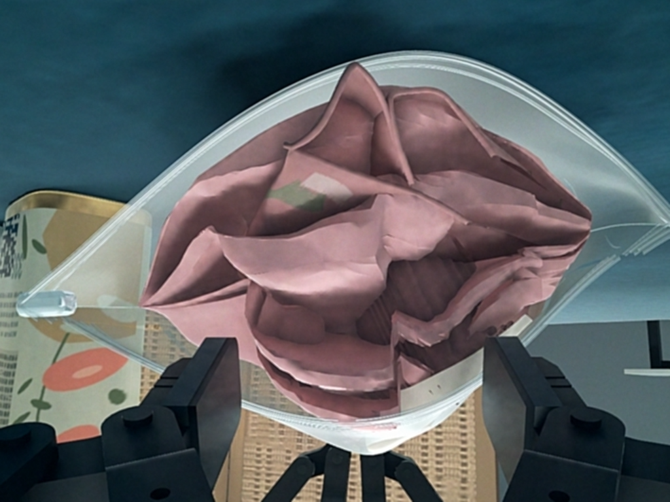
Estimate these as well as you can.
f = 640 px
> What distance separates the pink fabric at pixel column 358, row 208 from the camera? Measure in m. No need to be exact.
around 0.15m
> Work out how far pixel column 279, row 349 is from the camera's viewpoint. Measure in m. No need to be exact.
around 0.16m
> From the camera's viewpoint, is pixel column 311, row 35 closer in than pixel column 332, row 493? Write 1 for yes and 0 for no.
1
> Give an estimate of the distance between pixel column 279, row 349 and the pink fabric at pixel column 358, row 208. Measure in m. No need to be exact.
around 0.04m
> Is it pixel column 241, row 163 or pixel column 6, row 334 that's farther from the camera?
pixel column 6, row 334
